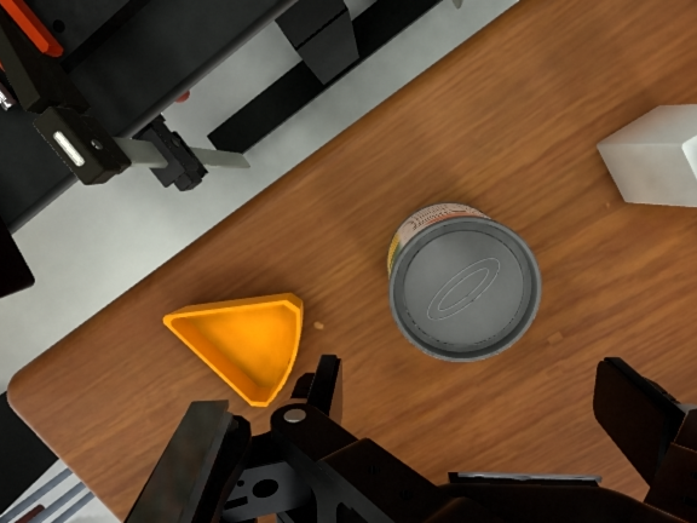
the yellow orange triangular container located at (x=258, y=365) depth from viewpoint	26.2 cm
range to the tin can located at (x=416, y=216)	22.7 cm
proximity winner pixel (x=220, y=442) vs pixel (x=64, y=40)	Pixel (x=220, y=442)
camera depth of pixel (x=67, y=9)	23.2 cm
